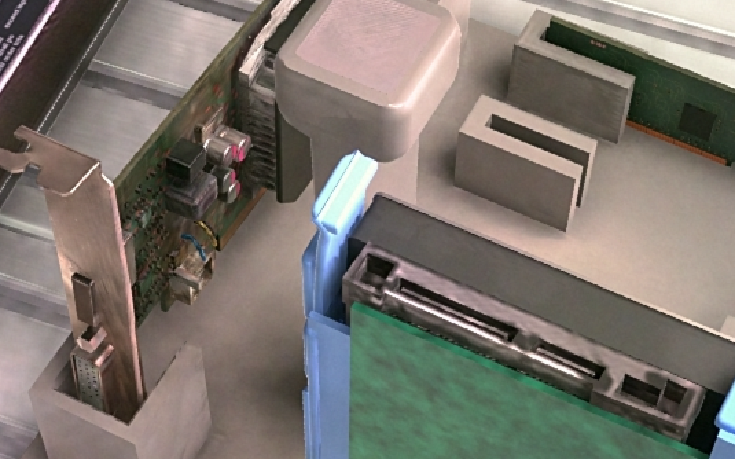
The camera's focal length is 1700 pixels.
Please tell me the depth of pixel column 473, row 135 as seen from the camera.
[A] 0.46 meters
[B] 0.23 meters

A

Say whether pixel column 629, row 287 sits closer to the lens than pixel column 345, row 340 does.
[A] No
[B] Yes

A

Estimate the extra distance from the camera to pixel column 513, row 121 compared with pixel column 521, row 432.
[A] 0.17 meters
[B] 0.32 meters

A

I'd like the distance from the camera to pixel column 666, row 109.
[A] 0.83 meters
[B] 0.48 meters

B

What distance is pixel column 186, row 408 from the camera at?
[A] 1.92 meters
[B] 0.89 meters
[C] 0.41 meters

C

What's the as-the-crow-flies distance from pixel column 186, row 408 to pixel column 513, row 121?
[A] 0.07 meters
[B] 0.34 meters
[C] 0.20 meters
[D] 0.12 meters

D

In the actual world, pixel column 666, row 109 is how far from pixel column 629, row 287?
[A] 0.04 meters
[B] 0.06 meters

B

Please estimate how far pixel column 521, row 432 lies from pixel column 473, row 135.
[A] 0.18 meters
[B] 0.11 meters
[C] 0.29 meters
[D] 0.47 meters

A

